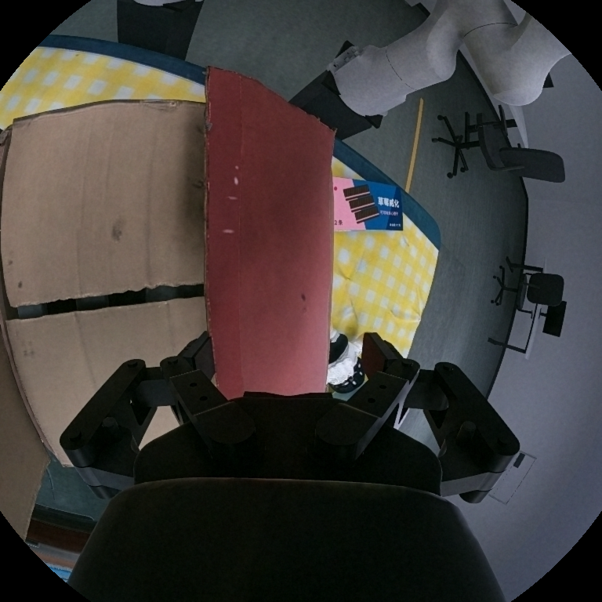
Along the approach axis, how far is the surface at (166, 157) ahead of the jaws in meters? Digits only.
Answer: 0.045
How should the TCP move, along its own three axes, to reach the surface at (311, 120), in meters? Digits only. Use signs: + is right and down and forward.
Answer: (0.017, -0.171, 0.078)
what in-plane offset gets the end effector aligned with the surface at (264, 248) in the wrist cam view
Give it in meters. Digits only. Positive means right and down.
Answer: (-0.016, -0.056)
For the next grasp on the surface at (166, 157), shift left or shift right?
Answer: left
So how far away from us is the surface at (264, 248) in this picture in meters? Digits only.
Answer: 0.154
